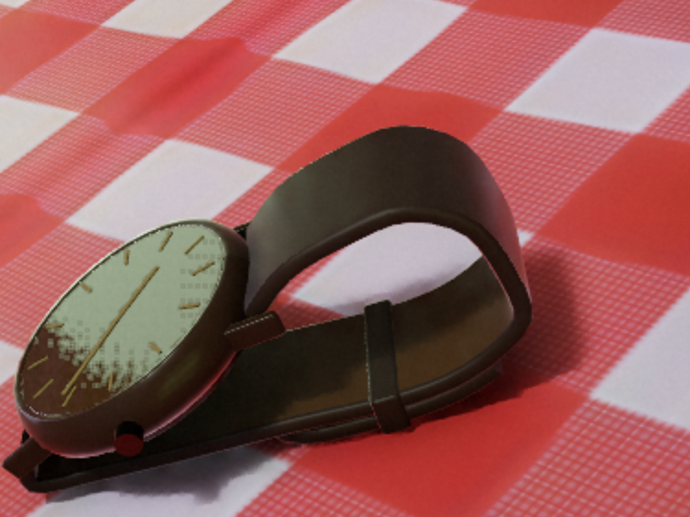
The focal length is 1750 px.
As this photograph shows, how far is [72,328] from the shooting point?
0.230m

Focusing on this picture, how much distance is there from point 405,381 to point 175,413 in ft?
0.099

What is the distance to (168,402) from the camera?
0.689 ft

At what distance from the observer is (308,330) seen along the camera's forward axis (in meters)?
0.237

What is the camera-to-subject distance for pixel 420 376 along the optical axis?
0.222 meters

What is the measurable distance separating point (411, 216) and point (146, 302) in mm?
39

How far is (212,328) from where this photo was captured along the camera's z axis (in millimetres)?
211

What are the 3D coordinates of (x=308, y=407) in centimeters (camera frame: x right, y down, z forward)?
(-0.5, 1.9, 22.3)

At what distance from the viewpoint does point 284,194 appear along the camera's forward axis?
22.2 centimetres

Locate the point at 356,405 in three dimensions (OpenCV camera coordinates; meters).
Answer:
(0.001, 0.019, 0.222)

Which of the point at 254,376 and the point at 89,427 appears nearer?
the point at 89,427

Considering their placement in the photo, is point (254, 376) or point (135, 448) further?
point (254, 376)

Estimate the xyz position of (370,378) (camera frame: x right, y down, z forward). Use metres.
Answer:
(0.003, 0.015, 0.224)

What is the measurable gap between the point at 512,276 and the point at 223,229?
3.9cm

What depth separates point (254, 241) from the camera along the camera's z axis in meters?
0.222

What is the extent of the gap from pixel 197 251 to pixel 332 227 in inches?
0.96

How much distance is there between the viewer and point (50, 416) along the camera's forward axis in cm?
21.6

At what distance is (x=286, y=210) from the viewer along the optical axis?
218 millimetres

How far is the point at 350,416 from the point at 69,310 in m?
0.042
